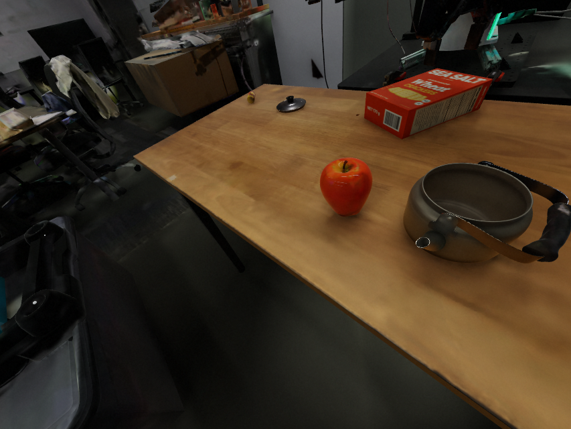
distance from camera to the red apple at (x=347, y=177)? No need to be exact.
About 27cm.
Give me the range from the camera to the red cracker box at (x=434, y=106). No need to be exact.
Depth: 42cm.
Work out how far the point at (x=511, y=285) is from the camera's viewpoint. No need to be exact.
I'd estimate 23cm.
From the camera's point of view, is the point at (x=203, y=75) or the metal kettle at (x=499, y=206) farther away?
It would be the point at (x=203, y=75).
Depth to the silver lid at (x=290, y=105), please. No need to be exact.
Roughly 65cm from the viewpoint.
